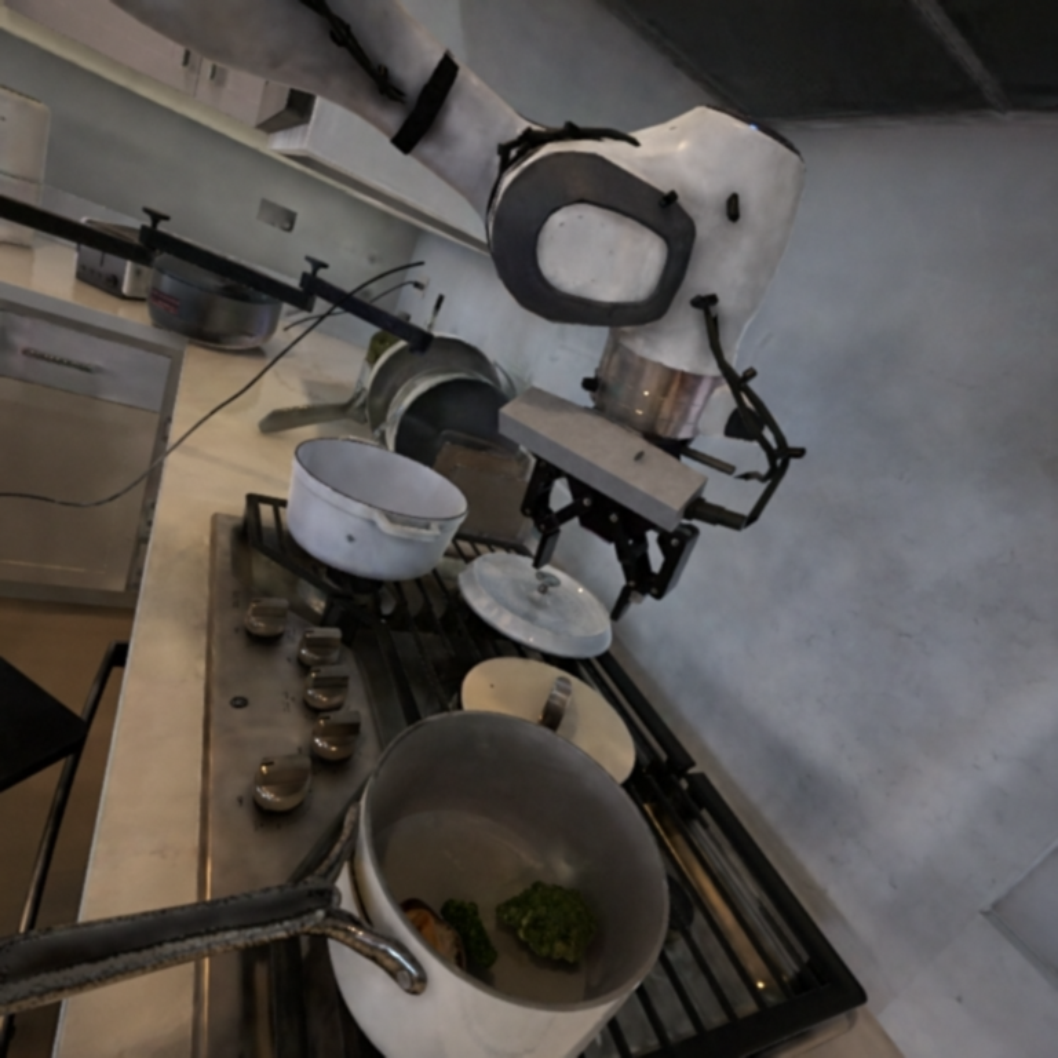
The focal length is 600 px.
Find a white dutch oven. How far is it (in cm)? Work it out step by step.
Location: (382, 515)
Opposite edges: (292, 475), (446, 546)
Span in pixels = sqrt((446 - 292)**2 + (546 - 475)**2) = 170 px
Physical span ~ 21.1 cm
Depth = focal length * physical span / span in pixels = 600 * 21.1 / 170 = 74.5 cm
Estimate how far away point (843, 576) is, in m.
0.654
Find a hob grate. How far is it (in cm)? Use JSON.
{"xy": [785, 1021], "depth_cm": 46.3}
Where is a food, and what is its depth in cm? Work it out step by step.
Location: (540, 905)
Opposite edges: (529, 942), (575, 889)
Span in pixels = sqrt((575 - 529)**2 + (942 - 889)**2) = 70 px
Physical span ~ 4.8 cm
Depth = focal length * physical span / span in pixels = 600 * 4.8 / 70 = 41.1 cm
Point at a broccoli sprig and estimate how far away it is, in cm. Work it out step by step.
Location: (469, 936)
Opposite edges: (451, 898), (493, 965)
Span in pixels = sqrt((493 - 451)**2 + (965 - 898)**2) = 79 px
Physical span ~ 4.7 cm
Depth = focal length * physical span / span in pixels = 600 * 4.7 / 79 = 35.7 cm
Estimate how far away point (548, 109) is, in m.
0.768
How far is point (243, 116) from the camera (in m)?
1.635
